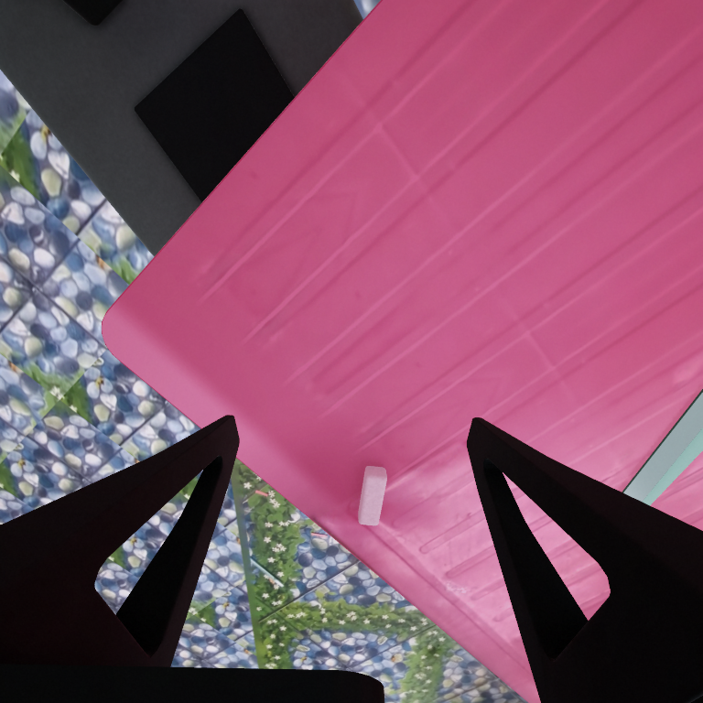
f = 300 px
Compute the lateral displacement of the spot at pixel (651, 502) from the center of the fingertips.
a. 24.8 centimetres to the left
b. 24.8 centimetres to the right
b. 24.8 centimetres to the right
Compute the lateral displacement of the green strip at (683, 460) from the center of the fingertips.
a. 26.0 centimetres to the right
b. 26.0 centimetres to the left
a. 26.0 centimetres to the right
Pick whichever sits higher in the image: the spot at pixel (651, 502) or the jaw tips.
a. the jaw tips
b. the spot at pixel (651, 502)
a. the jaw tips
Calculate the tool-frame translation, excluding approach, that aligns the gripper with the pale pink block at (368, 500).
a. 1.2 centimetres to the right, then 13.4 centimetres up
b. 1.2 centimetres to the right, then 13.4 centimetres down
b. 1.2 centimetres to the right, then 13.4 centimetres down
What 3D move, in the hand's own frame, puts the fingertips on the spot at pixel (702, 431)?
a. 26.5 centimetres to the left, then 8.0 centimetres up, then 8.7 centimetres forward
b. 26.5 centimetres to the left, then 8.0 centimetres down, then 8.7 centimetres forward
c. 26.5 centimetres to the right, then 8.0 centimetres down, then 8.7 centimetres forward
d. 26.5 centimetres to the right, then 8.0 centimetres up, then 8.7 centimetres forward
c. 26.5 centimetres to the right, then 8.0 centimetres down, then 8.7 centimetres forward
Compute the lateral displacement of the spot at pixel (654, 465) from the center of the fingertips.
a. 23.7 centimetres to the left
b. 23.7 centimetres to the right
b. 23.7 centimetres to the right
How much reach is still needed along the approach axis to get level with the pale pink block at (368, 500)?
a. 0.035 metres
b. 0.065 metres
b. 0.065 metres
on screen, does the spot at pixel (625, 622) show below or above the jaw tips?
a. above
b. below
b. below
